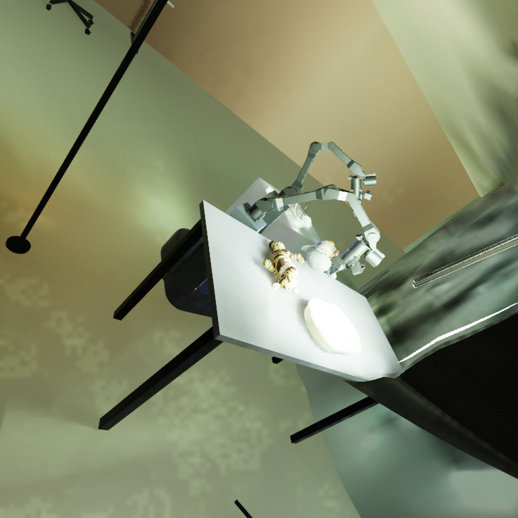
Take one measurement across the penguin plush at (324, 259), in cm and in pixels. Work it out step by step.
True span: about 18.2 cm
Edges: (317, 243), (333, 279)
Apparent span = sqrt((333 - 317)^2 + (279 - 243)^2) = 39 px
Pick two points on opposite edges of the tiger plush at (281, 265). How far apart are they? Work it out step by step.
True span: about 13.0 cm
Edges: (263, 261), (297, 270)
Apparent span = sqrt((297 - 263)^2 + (270 - 261)^2) = 35 px
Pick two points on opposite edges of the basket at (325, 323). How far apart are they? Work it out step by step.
True span: about 23.7 cm
Edges: (311, 299), (347, 353)
Apparent span = sqrt((347 - 311)^2 + (353 - 299)^2) = 65 px
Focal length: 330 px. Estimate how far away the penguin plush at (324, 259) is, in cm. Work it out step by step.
Depth = focal length * true span / apparent span = 330 * 18.2 / 39 = 154.0 cm
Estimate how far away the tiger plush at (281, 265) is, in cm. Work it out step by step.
Depth = focal length * true span / apparent span = 330 * 13.0 / 35 = 122.6 cm
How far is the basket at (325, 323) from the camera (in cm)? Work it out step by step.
Depth = focal length * true span / apparent span = 330 * 23.7 / 65 = 120.3 cm
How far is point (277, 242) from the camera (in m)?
1.375
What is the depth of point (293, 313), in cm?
120.0
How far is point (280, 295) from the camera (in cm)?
122.1
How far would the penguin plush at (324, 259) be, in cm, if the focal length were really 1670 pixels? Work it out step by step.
Depth = focal length * true span / apparent span = 1670 * 18.2 / 39 = 779.3 cm
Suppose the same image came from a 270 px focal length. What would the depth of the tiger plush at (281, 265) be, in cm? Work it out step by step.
Depth = focal length * true span / apparent span = 270 * 13.0 / 35 = 100.3 cm
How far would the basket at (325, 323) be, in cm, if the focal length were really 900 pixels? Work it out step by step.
Depth = focal length * true span / apparent span = 900 * 23.7 / 65 = 328.2 cm
